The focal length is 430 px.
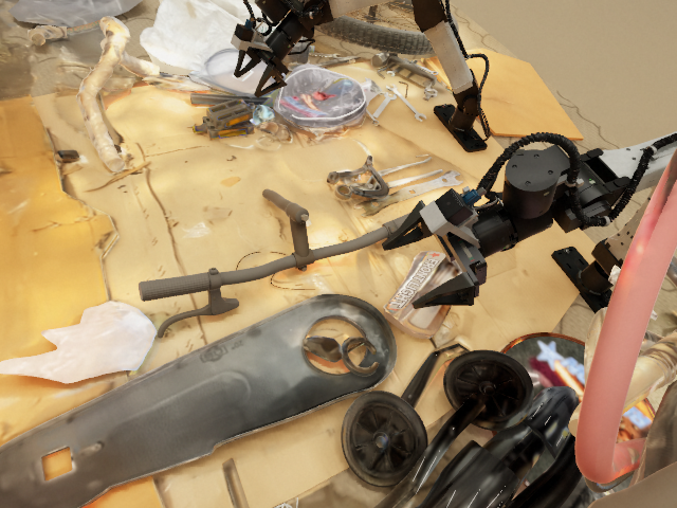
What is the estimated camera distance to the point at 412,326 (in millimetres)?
798

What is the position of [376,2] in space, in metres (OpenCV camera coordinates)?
(0.084, -0.560, 0.955)

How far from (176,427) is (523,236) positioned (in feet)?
1.850

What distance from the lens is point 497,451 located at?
673 mm

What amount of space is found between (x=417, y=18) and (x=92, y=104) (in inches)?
29.54

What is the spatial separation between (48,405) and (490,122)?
4.131 feet

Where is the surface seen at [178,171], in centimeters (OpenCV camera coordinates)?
(-36.8, -18.8, 98.3)

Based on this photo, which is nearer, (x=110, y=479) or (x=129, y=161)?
(x=110, y=479)

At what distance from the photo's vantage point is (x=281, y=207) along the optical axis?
851mm

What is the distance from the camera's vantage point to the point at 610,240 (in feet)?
2.703

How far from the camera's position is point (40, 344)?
0.694 metres

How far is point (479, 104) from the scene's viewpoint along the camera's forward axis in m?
1.079

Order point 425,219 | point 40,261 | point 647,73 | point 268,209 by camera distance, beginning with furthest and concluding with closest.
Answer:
point 647,73 → point 268,209 → point 40,261 → point 425,219

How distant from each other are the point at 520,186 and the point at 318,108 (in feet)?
2.580

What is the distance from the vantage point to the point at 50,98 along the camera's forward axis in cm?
106.9

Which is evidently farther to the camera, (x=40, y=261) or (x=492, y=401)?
(x=40, y=261)

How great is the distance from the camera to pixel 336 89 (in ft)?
3.863
